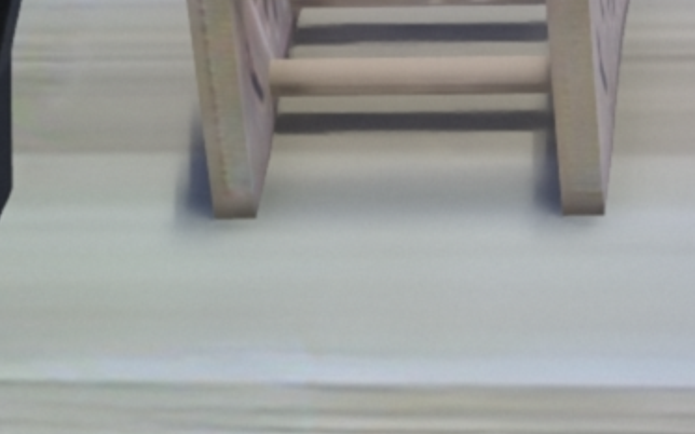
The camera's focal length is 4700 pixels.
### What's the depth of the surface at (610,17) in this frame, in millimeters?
972 millimetres.

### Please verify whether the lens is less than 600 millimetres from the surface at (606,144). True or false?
False.

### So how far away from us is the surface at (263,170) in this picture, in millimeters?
973 millimetres.

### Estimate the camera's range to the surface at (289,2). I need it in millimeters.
1011 millimetres.

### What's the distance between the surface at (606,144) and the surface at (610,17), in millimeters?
29 millimetres.

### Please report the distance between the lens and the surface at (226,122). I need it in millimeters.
949 millimetres.

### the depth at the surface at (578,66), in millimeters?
933 millimetres.

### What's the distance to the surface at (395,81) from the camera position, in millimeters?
978 millimetres.

